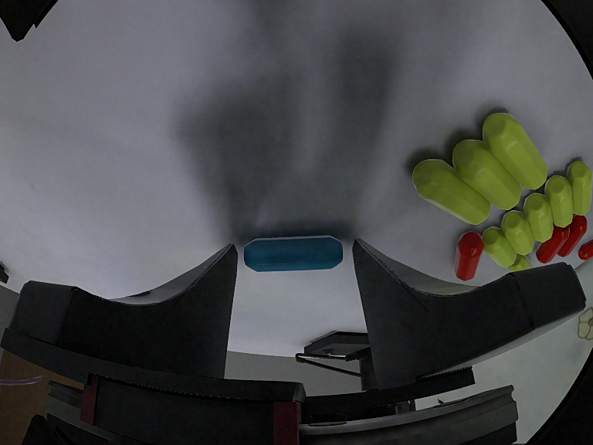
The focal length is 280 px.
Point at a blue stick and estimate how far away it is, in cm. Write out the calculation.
Location: (272, 256)
Endpoints: (244, 255), (342, 251)
Size in pixels = √((342 - 244)² + (255 - 251)²) = 98 px
True size ≈ 5.1 cm
Depth = focal length × true size / size in pixels = 280 × 5.1 / 98 = 14.6 cm
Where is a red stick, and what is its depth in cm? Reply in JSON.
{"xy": [466, 248], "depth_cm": 14.2}
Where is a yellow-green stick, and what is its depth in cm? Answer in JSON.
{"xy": [520, 155], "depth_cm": 8.0}
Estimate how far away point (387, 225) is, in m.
0.143
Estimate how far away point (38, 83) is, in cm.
6.4
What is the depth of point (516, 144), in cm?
7.6
